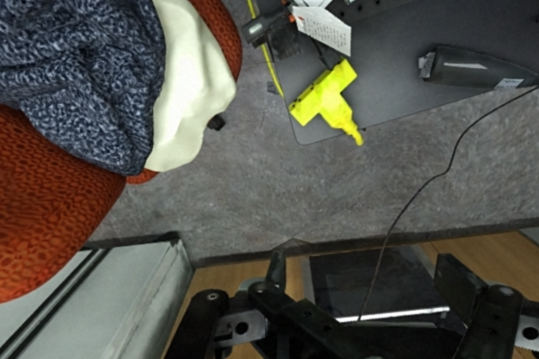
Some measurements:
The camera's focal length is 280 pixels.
### Q: fingertip offset to pixel (x=289, y=79) in gripper frame (cm)?
left by 5.5, up by 15.4 and forward by 32.2

### Q: fingertip offset to pixel (x=298, y=39) in gripper frame (cm)?
left by 4.2, up by 20.6 and forward by 31.0

### Under 70 centimetres from my fingertips to the yellow power outlet splitter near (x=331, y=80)? Write 1 for yes and 0 for no.
1

